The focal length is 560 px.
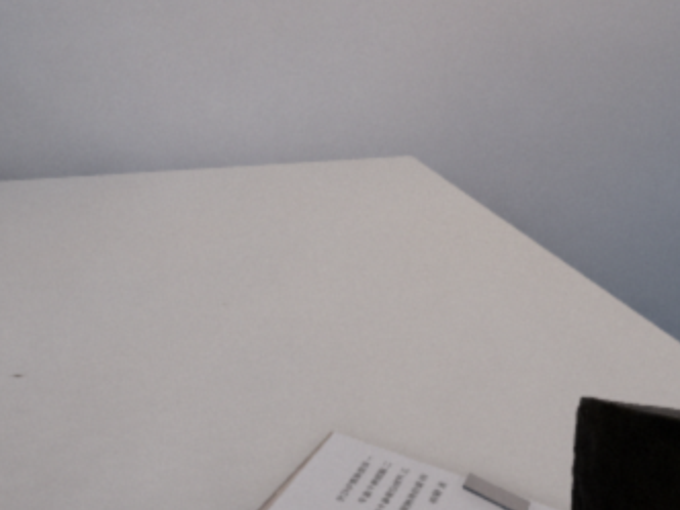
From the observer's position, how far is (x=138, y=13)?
0.620 metres

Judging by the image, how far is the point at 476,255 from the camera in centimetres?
48.2

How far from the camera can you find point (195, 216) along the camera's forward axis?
1.795ft

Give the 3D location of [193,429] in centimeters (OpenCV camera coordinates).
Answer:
(-7.7, 8.8, 27.6)

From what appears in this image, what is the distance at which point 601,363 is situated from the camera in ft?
1.154

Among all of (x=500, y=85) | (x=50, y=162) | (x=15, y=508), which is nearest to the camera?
(x=15, y=508)

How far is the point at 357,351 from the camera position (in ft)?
1.142

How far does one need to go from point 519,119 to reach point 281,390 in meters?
0.602

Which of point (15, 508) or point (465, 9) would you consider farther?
point (465, 9)

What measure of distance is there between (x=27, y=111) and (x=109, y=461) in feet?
1.786

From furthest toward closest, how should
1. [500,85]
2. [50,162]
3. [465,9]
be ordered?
1. [500,85]
2. [465,9]
3. [50,162]

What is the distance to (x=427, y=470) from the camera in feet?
0.855

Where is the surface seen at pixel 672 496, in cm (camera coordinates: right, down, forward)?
(4.0, 3.0, 7.9)

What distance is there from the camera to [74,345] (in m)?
0.335

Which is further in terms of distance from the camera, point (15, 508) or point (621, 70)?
point (621, 70)

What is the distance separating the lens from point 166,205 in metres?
0.573

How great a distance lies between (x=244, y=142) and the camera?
0.713m

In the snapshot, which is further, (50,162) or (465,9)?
(465,9)

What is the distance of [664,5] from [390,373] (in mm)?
683

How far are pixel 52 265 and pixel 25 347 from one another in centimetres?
12.5

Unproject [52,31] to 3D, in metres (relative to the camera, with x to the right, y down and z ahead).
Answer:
(-0.340, -0.263, 0.603)

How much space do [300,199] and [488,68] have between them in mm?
325

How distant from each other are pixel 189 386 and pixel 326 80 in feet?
1.640
